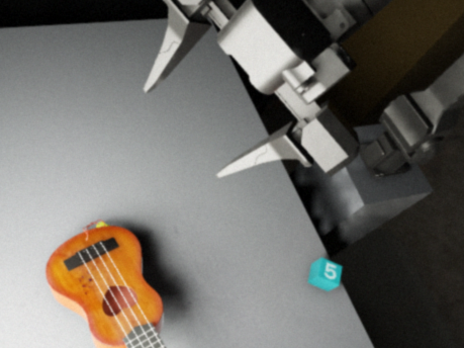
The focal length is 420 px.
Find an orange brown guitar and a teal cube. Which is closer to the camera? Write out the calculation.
Orange brown guitar: at (116, 311), depth: about 46.9 cm
Teal cube: at (323, 278), depth: about 54.1 cm
Comparison: 46.9 < 54.1
Closer: orange brown guitar
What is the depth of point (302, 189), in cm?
80.6
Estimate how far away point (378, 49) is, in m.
1.355
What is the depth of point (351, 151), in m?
0.279
